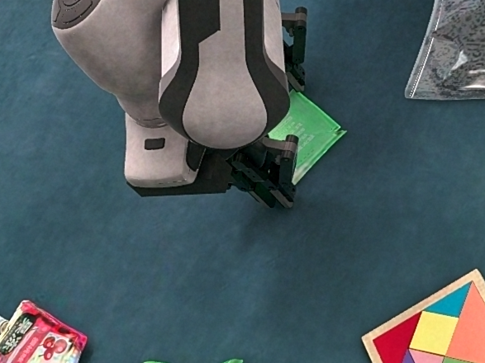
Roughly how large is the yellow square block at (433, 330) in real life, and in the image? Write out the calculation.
Real size ≈ 3.6 cm
Edges: (426, 352), (440, 314)
Apparent size = sqrt((440 - 426)^2 + (352 - 314)^2) = 40 px
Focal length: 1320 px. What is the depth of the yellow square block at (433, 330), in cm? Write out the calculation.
Distance from the camera = focal length * real size / apparent size = 1320 * 3.6 / 40 = 118.8 cm
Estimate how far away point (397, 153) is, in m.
1.259
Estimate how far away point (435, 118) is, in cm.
125.9
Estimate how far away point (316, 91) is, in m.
1.357
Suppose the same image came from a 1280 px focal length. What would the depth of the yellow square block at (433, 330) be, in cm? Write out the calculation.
Distance from the camera = focal length * real size / apparent size = 1280 * 3.6 / 40 = 115.2 cm
